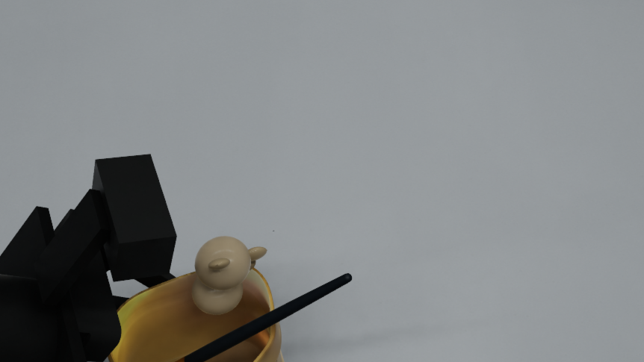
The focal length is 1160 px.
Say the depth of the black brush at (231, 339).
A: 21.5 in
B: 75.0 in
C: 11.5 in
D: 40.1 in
A
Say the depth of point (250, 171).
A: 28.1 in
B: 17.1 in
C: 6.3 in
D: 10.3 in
A
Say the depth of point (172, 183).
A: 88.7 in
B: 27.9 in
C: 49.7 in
B
